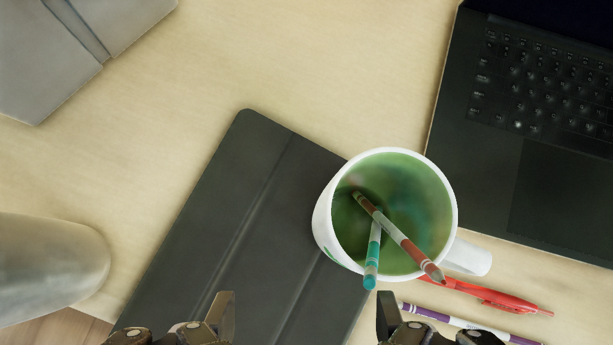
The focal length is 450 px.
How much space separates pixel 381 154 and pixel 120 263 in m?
0.27

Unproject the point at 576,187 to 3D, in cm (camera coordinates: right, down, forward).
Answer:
(27.4, 1.5, 45.5)

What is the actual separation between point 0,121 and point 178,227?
7.94 inches

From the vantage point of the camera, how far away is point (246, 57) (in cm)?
46.2

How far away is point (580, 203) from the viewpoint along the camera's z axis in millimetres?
452

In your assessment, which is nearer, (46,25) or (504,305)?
(46,25)

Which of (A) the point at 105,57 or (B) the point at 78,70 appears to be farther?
(A) the point at 105,57

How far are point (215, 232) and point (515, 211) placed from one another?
29.4cm

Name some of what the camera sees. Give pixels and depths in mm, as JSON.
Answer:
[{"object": "red pen", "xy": [482, 291], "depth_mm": 432}, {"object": "orange pencil", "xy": [380, 218], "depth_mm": 346}, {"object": "teal pencil", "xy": [370, 281], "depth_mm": 244}]

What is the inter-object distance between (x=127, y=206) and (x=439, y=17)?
1.245 feet

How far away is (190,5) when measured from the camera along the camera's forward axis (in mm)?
465

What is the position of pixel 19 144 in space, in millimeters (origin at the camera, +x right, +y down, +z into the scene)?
(-274, -27, 427)

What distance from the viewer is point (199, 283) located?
0.41 m

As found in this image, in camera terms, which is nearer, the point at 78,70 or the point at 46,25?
the point at 46,25

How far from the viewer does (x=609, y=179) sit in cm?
45.9

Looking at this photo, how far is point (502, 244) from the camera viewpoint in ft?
1.49

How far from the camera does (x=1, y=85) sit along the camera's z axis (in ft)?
1.13

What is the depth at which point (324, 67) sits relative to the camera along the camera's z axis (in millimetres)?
467
